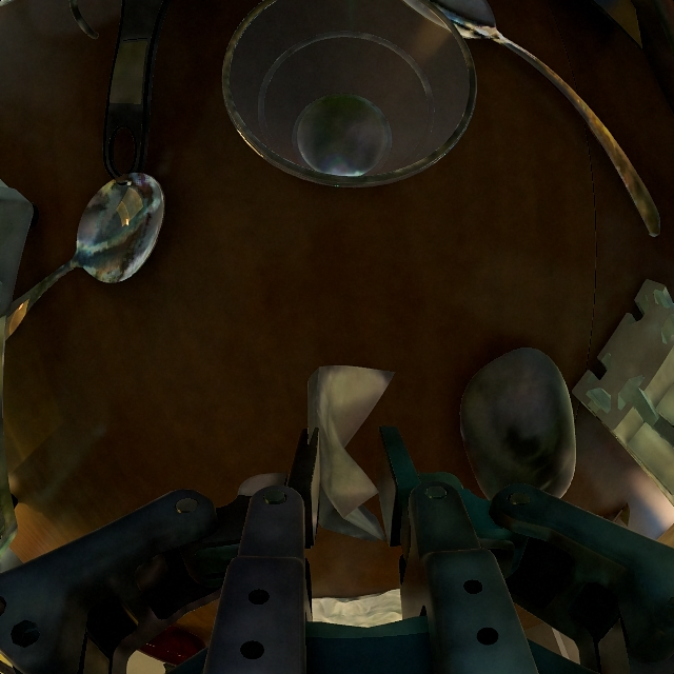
How far away does point 603,79 sit from the point where this was shot, in cm? Format: JSON
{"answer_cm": 8.7}
Distance from camera to the black computer mouse at 532,429: does it exceed 20 cm? Format: JSON
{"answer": false}
Now find how far the black computer mouse at 532,429 is from the metal spoon at 121,213. Use cm. Format: JSON
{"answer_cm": 19.5}
Is the clear drinking glass at 321,107 more than 16 cm from where the picture was taken? Format: JSON
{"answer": false}
how far point 387,459 from the clear drinking glass at 321,107
Use cm. Format: JSON
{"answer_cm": 11.7}
